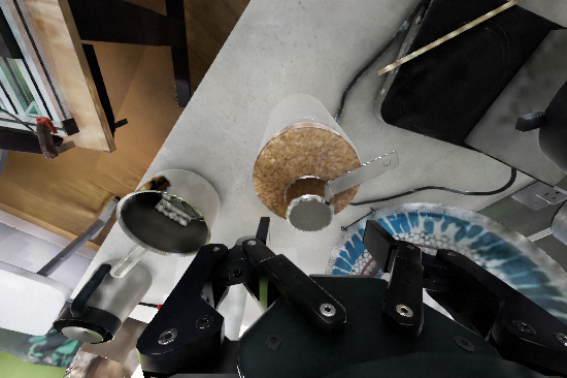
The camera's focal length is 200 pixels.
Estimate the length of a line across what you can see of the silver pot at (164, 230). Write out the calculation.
True span: about 17.0 cm
Opposite edges: (147, 180), (171, 257)
Span in the image = sqrt((171 - 147)^2 + (257 - 180)^2) = 81 px
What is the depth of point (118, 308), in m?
0.529
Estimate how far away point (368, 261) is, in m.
0.489
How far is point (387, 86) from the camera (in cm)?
32.3
